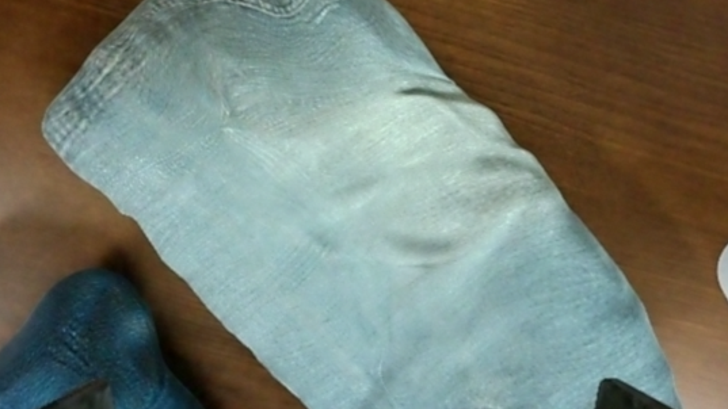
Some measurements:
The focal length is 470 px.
Cam view up-or-down from the tool axis for the folded light blue jeans at (x=251, y=95): Up.
offset from gripper axis to the surface at (x=260, y=64): Left 3.5 cm, up 5.8 cm.
TCP lateral offset to the folded light blue jeans at (x=251, y=95): Left 3.8 cm.
lateral correction for the surface at (x=719, y=3): Right.
